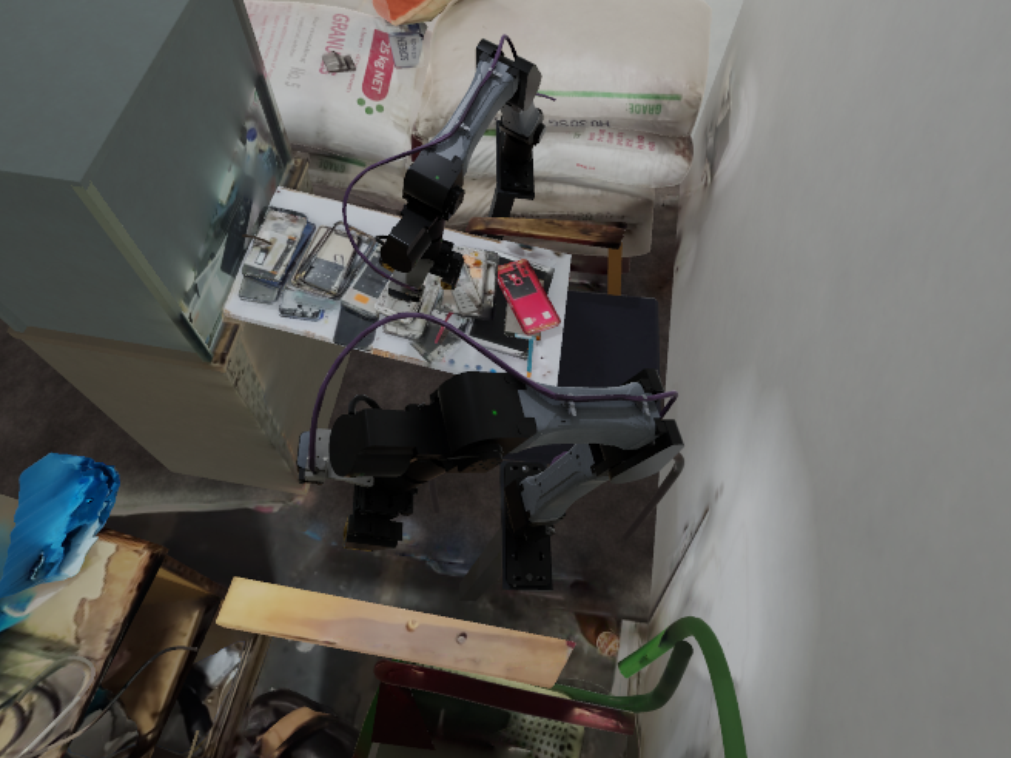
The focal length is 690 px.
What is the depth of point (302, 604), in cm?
104.1
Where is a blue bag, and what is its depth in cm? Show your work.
Position in the image: (42, 539)
Edges: (48, 582), (74, 456)
Span in the image = √((74 - 48)² + (582 - 456)²) = 129 px
Physical span ≈ 18.4 cm
Distance = focal length × physical span / span in the image = 690 × 18.4 / 129 = 98.4 cm
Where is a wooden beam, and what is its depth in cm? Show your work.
Position in the image: (370, 638)
Edges: (223, 600), (565, 664)
Span in the image = √((565 - 223)² + (664 - 600)²) = 348 px
Physical span ≈ 51.9 cm
Distance = focal length × physical span / span in the image = 690 × 51.9 / 348 = 102.9 cm
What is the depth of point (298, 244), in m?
1.286
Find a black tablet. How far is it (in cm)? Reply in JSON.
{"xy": [480, 332], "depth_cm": 127.8}
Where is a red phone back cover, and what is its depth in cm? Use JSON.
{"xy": [530, 295], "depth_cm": 133.1}
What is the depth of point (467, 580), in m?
1.603
